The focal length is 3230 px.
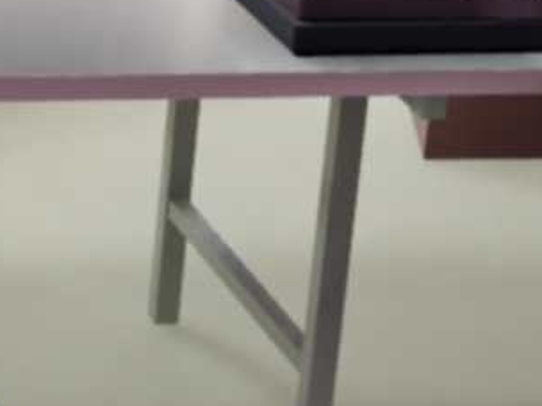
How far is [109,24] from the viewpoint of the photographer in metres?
3.98

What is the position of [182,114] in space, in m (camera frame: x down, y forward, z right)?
(-0.134, 4.913, -0.134)

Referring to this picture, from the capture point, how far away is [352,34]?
12.921 ft

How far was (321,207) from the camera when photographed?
4.33 m

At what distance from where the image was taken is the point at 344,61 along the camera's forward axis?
12.908 feet

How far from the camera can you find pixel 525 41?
4028 mm

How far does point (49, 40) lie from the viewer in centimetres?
389.5

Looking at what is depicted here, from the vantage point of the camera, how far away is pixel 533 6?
4.02 m

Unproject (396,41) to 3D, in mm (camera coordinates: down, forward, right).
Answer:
(-198, 3964, 154)

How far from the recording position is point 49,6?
402.6 cm

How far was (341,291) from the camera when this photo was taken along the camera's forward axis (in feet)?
14.30

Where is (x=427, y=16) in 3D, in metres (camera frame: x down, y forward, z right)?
(-0.230, 3.980, 0.192)
